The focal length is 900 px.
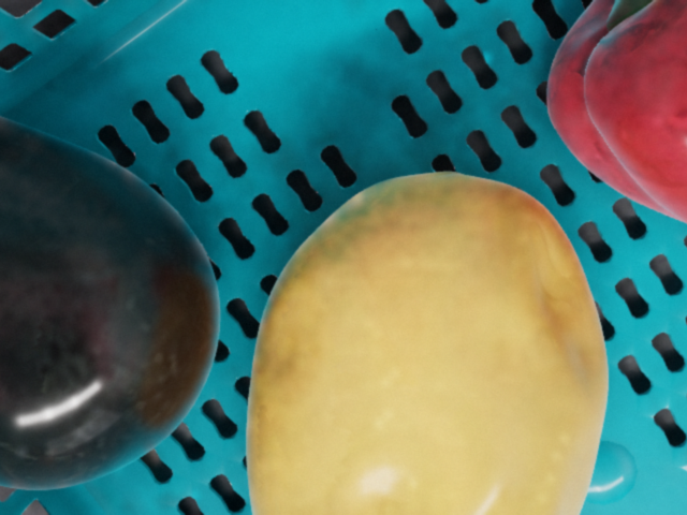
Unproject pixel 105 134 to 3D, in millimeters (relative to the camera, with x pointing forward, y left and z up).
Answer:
(194, 51, 26)

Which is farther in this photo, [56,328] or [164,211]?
[164,211]

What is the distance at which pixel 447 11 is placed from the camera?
0.625 ft

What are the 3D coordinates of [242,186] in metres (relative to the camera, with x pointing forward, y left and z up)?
(0.191, 0.021, 0.015)

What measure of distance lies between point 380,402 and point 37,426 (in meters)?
0.05

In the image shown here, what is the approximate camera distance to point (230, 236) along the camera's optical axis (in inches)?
7.79

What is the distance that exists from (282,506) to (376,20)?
99mm

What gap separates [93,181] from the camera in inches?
6.02

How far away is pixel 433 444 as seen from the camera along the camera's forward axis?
14.1 centimetres

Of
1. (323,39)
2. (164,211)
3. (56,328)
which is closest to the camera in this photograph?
(56,328)

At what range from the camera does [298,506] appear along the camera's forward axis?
0.15 meters

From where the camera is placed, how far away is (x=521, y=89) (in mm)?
188

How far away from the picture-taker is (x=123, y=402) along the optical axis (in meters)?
0.15

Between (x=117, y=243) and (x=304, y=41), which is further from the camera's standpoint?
(x=304, y=41)

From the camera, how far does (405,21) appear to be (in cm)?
19.1

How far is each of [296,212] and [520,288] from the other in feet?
0.20

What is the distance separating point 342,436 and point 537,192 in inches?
2.98

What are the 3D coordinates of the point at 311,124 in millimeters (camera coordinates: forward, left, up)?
(189, 7, 28)

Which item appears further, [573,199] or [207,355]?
[573,199]

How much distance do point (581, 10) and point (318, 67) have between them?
5.6cm

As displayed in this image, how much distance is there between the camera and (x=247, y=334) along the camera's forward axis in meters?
0.20

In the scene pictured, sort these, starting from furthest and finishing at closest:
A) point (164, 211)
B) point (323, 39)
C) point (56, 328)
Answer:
point (323, 39)
point (164, 211)
point (56, 328)

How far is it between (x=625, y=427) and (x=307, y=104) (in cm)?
10.0
